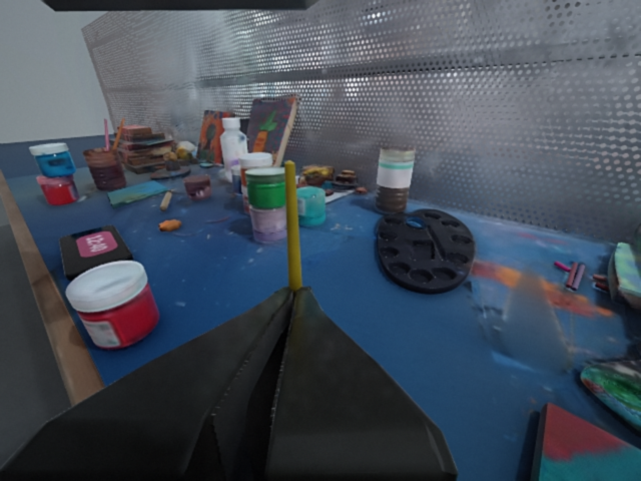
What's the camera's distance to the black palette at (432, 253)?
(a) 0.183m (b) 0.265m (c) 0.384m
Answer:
c
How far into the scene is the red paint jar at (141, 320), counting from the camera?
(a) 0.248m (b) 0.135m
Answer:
a
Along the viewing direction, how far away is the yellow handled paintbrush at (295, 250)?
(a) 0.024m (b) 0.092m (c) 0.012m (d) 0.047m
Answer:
b
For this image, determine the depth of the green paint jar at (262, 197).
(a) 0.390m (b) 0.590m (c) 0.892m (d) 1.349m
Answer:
a
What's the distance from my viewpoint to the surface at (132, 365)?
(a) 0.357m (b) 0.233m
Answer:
b
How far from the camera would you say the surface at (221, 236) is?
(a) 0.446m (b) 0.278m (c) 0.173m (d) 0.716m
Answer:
a
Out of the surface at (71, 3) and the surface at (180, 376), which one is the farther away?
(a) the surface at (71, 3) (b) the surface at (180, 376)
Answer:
b
